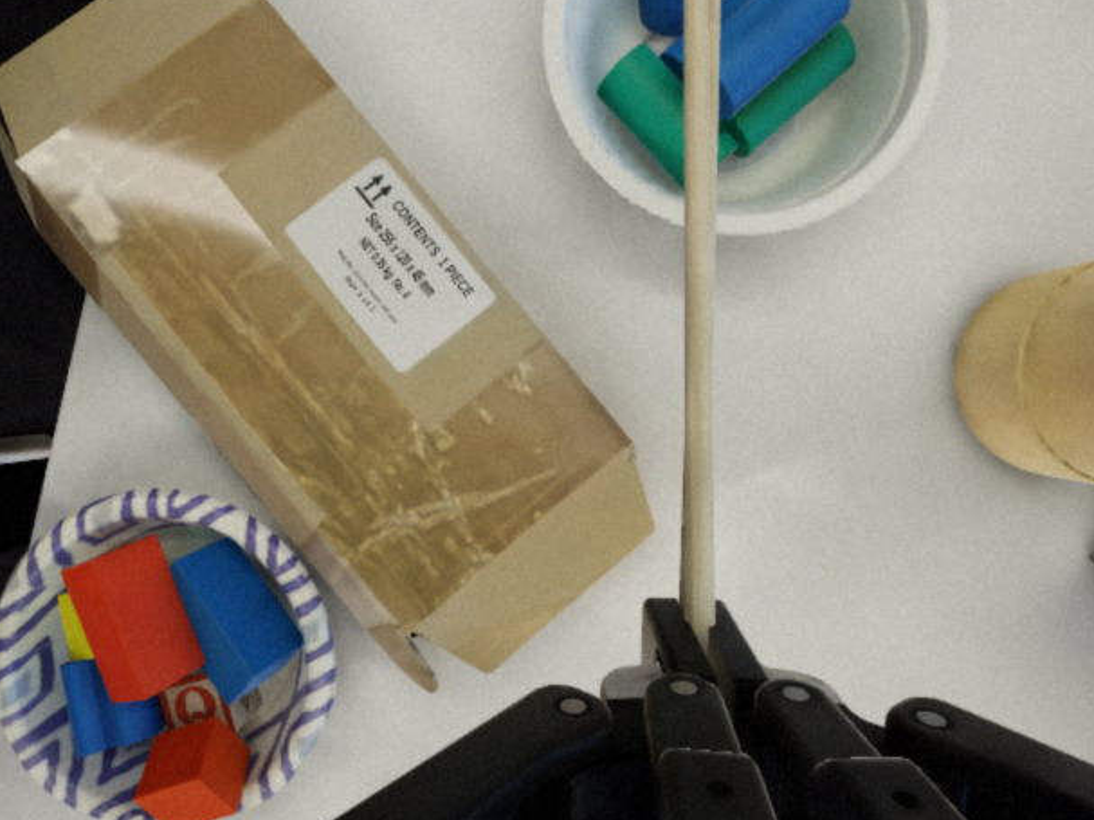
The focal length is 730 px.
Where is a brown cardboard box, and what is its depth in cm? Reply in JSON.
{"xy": [507, 492], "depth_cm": 29.3}
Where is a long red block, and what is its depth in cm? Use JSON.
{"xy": [155, 653], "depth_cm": 29.8}
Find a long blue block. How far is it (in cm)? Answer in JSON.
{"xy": [256, 619], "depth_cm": 31.6}
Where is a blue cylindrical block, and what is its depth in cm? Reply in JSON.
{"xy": [770, 33], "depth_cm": 27.8}
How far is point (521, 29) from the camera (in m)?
0.344
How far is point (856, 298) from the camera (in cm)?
34.1
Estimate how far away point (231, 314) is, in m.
0.291
